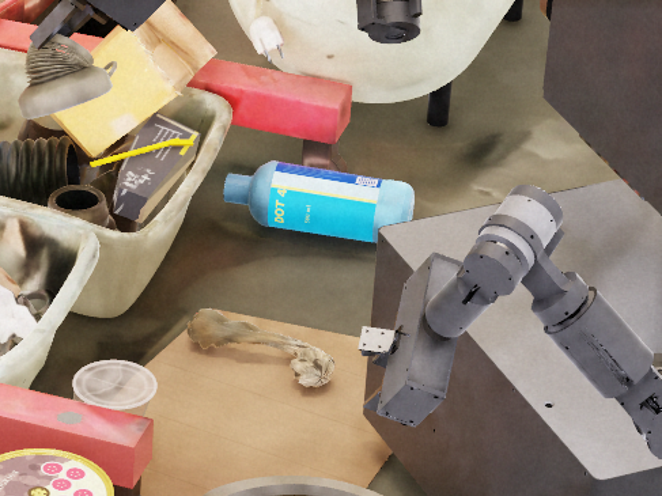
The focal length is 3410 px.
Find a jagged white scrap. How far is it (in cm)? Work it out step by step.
Position in the image: (2, 321)
Endpoints: (1, 285), (8, 339)
Size in the image = √((8 − 1)² + (339 − 285)²) = 54 px
Actual size ≈ 7.2 cm
Distance = focal length × actual size ÷ size in the image = 3410 × 7.2 ÷ 54 = 454.7 cm
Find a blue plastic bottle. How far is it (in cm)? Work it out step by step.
Position in the image: (325, 192)
Endpoints: (247, 189), (411, 216)
Size in the image = √((411 − 247)² + (216 − 189)²) = 166 px
Actual size ≈ 22.5 cm
Distance = focal length × actual size ÷ size in the image = 3410 × 22.5 ÷ 166 = 462.2 cm
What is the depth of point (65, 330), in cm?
441.0
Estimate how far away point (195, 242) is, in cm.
459.9
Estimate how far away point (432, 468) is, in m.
4.018
